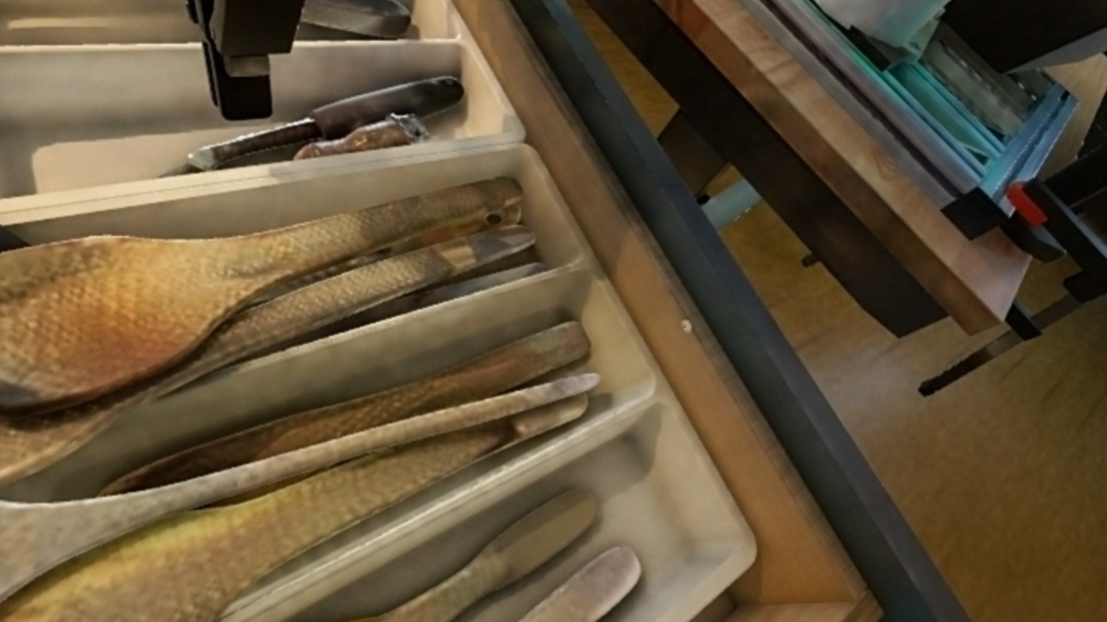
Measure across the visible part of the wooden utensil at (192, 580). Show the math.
Actual span ≈ 4.1 cm
Opposite edges: (159, 519), (214, 620)
Apparent span = √((214 − 159)² + (620 − 519)²) = 115 px
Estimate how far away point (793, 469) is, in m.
0.28
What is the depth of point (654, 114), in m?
1.80
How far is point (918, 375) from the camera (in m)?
1.66
